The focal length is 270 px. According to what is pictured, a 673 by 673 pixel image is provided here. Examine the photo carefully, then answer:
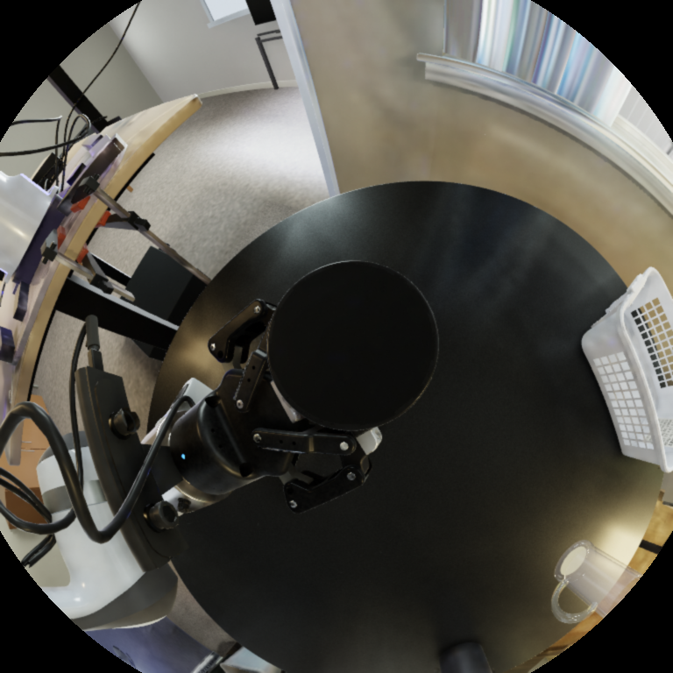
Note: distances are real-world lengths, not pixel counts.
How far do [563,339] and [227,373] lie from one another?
45.4 cm

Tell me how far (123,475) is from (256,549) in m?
0.318

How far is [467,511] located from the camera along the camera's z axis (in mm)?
281

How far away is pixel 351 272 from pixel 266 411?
10.3 centimetres

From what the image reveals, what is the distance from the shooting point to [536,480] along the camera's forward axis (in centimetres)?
27.1

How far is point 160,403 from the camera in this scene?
39.4 cm

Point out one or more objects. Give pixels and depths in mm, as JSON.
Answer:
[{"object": "black round lid", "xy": [334, 337], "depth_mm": 122}, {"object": "white container", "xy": [626, 351], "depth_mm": 201}]

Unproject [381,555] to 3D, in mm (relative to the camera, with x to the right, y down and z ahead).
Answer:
(63, 305, 283)

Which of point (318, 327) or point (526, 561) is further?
point (526, 561)

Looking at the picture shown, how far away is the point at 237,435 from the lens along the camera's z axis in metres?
0.171

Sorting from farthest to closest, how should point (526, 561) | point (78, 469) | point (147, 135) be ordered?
point (147, 135)
point (526, 561)
point (78, 469)

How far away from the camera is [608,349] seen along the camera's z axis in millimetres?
236

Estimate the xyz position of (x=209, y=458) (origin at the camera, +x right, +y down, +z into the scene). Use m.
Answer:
(-0.082, 0.079, 0.148)

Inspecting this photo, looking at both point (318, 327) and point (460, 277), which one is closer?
point (318, 327)

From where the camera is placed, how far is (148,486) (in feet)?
0.400

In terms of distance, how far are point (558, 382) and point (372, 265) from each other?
375 millimetres

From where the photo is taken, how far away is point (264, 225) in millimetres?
1394

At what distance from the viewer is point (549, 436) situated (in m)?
0.284
